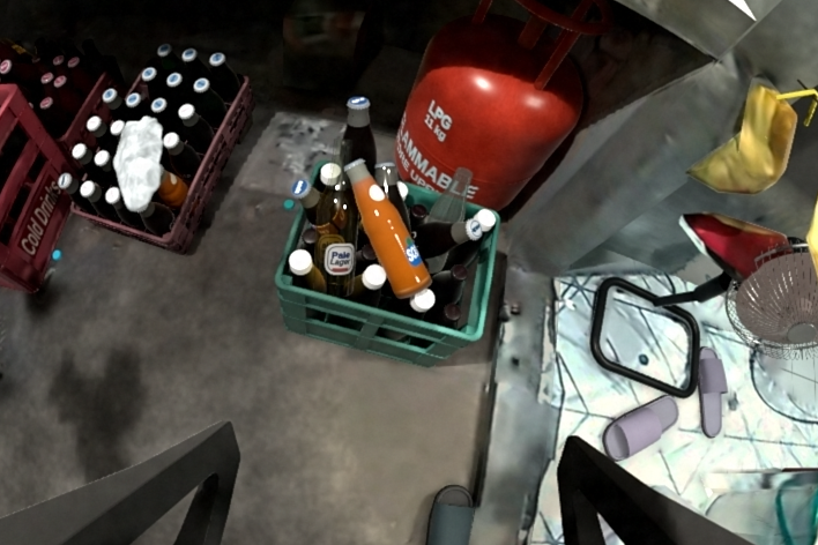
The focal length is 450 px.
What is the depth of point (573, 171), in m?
0.711
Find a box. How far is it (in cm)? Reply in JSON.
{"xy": [339, 39], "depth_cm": 82.1}
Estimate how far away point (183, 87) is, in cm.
68.1
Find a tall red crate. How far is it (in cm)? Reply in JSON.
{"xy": [1, 266], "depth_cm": 61.2}
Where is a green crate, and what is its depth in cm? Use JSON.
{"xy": [367, 343], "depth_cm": 80.7}
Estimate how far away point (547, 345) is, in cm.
92.6
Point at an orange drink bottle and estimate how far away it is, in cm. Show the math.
Location: (389, 236)
Edge pixels: (354, 166), (416, 294)
Size in pixels = sqrt((416 - 354)**2 + (294 - 166)**2) = 142 px
Real size ~ 19.1 cm
Depth = focal length * real size / size in pixels = 450 * 19.1 / 142 = 60.5 cm
